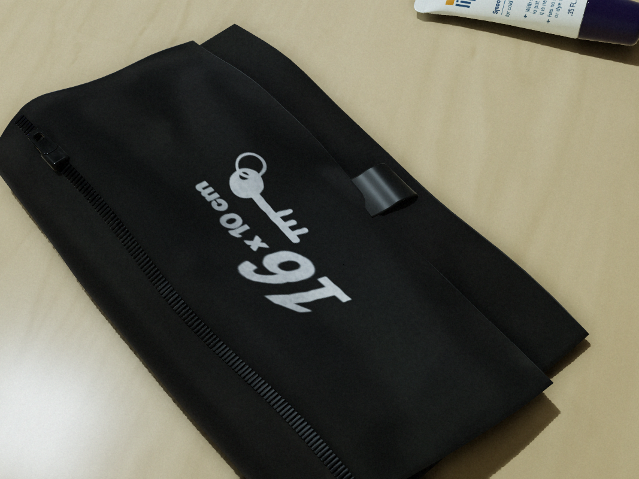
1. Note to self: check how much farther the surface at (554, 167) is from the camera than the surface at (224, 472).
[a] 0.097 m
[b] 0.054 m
b
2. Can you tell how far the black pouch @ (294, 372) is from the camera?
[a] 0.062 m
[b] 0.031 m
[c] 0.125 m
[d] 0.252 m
d
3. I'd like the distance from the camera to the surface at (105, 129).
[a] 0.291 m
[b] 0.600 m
a
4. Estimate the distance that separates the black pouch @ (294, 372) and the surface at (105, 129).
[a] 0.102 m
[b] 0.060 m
a
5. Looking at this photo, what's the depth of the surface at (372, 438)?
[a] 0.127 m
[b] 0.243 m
b
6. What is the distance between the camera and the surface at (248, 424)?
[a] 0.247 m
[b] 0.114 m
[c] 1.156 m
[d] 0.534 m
a
